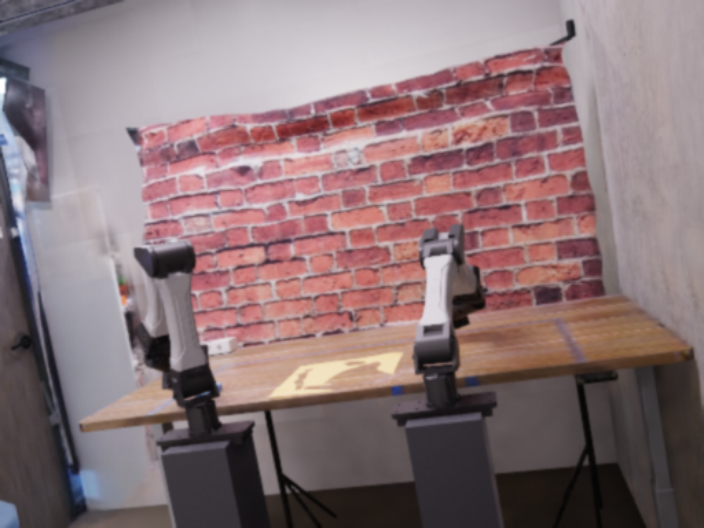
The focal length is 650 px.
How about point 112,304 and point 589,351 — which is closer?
point 589,351

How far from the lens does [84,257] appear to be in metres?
3.23

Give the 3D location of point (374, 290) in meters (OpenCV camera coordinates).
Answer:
(0.078, 0.092, 2.236)

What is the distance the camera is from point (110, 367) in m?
3.27

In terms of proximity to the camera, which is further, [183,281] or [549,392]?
[549,392]

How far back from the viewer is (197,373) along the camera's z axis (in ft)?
4.42

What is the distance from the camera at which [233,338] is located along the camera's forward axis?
2318 millimetres

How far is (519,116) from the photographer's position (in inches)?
82.99

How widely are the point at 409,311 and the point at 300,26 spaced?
1458 mm

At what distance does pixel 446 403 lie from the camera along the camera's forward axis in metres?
1.21

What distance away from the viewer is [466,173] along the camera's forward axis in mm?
2139

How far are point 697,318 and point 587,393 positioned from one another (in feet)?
5.35

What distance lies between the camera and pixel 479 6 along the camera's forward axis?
107.69 inches

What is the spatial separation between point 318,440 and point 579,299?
1.52m

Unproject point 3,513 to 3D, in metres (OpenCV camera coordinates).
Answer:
(-1.345, 0.963, 2.502)

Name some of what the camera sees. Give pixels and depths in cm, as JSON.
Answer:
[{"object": "pale yellow sheet", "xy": [387, 366], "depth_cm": 167.6}]

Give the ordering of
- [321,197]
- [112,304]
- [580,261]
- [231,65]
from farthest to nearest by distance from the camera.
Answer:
[112,304] > [231,65] > [321,197] > [580,261]

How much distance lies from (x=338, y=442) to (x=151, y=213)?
54.96 inches
